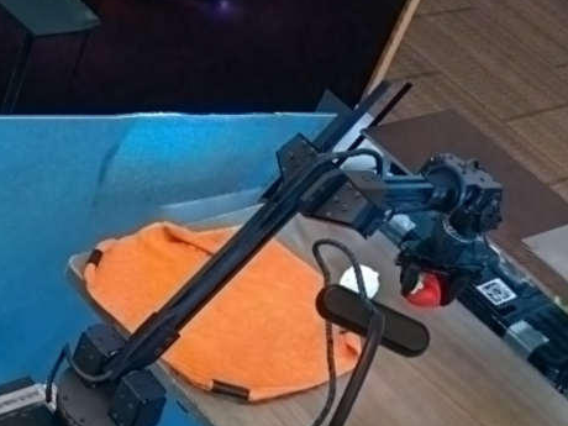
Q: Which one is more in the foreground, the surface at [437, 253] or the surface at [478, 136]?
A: surface at [437, 253]
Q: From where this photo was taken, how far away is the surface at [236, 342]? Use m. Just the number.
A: 1.56
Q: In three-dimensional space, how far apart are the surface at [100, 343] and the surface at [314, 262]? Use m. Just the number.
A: 0.49
